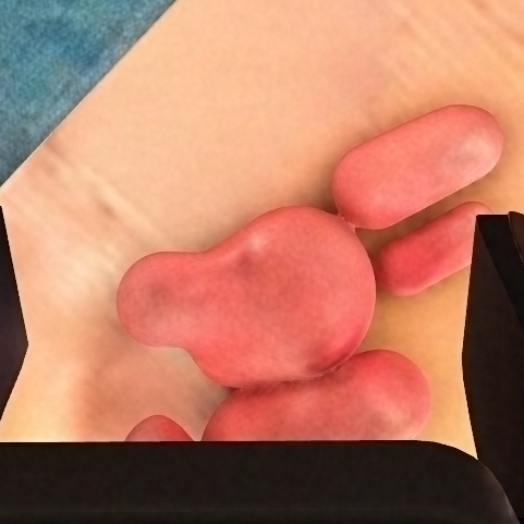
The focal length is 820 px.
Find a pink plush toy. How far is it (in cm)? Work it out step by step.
Pixel: (271, 291)
Endpoints: (300, 206), (418, 432)
Span in pixels = √((418 − 300)² + (432 − 206)²) = 255 px
Real span ≈ 4.1 cm
Depth = focal length × real span ÷ span in pixels = 820 × 4.1 ÷ 255 = 13.2 cm
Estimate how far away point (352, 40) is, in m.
0.15
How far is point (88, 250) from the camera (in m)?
0.15
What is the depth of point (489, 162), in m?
0.14
